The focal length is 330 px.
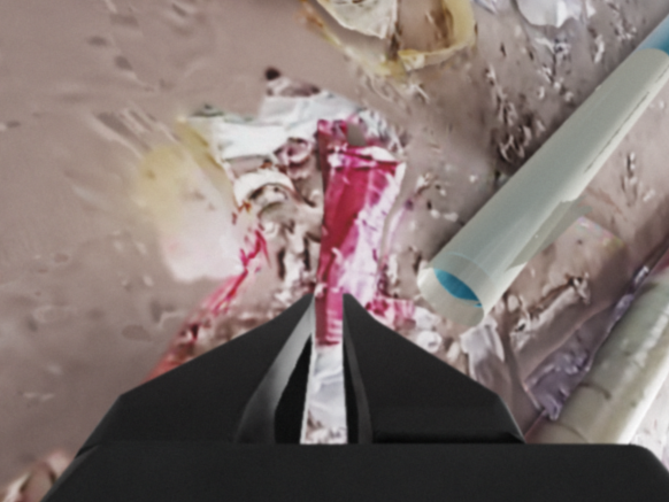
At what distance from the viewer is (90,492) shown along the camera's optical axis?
3.5 cm

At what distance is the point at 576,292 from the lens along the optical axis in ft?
1.771

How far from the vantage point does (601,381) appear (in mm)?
469

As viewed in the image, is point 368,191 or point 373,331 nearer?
point 373,331

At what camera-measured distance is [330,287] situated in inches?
13.50

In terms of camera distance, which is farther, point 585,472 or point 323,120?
point 323,120

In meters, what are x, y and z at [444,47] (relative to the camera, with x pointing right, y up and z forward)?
(0.141, 0.260, 0.425)

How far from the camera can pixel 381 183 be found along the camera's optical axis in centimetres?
36.6

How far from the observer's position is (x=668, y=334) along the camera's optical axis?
0.518 meters

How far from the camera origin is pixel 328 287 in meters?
0.341

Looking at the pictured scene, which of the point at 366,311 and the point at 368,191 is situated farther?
the point at 368,191

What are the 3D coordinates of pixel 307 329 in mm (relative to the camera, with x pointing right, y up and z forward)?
(-8, -23, 96)

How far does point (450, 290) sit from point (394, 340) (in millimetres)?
366

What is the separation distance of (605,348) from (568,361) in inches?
2.74

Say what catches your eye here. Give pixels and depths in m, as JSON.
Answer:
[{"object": "flat greyish-purple scrap", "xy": [567, 361], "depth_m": 0.509}, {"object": "long tube", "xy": [528, 230], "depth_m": 0.368}]

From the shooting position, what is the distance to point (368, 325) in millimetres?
78

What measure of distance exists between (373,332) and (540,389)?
1.702 feet

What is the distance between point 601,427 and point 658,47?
2.186 ft
